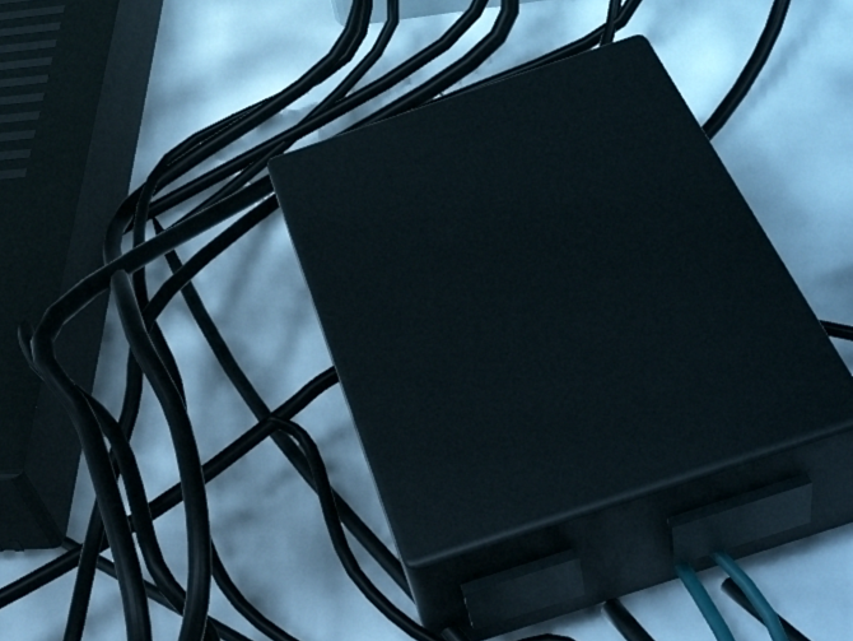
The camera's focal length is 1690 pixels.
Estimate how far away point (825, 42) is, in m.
0.580
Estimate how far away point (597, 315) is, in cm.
47.2
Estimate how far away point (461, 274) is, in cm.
49.2
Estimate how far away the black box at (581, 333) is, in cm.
46.6
